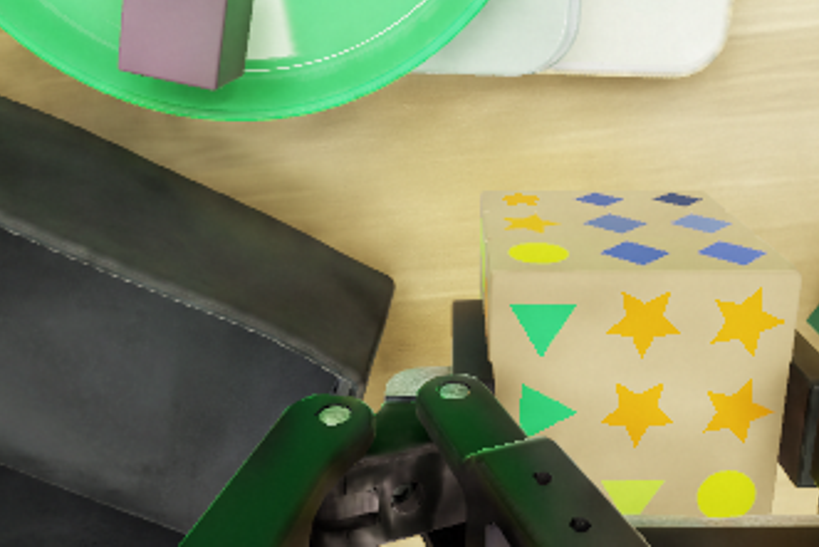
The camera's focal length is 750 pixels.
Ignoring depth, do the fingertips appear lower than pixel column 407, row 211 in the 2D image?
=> Yes
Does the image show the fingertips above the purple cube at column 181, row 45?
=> No
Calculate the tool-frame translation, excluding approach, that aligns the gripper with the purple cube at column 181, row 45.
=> 10.2 cm left, then 6.1 cm up
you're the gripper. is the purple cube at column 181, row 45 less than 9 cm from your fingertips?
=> No
